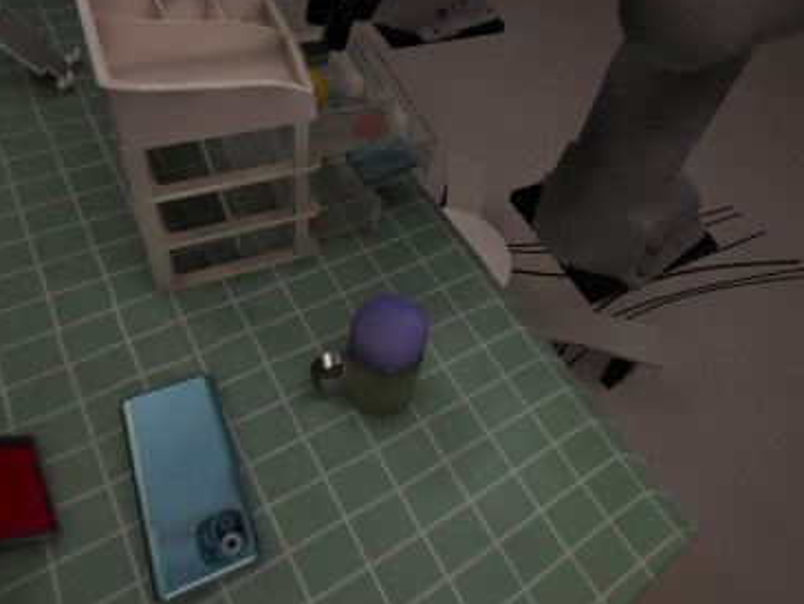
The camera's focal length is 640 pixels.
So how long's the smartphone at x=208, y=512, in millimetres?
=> 162
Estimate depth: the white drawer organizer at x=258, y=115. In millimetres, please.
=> 504
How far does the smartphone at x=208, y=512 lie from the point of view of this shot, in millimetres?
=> 478
